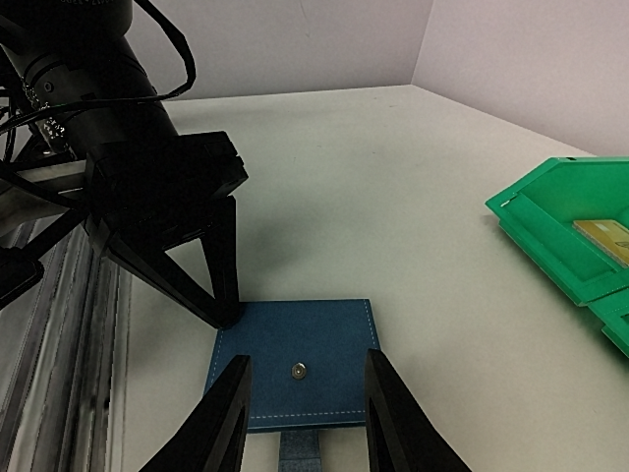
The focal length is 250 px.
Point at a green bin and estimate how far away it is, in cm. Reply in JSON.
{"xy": [588, 272], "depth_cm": 19.0}
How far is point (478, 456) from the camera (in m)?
0.139
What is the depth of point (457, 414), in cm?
15.3
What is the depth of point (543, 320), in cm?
20.2
